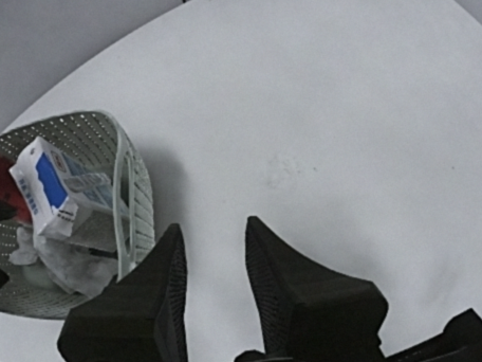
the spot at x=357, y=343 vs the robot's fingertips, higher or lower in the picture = Lower
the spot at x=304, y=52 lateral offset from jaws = Right: 11 cm
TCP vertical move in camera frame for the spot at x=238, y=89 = Up
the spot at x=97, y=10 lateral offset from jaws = Left: 13 cm
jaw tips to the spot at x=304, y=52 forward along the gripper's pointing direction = 21 cm
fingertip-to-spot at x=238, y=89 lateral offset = Right: 3 cm
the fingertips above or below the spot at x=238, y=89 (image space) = Below
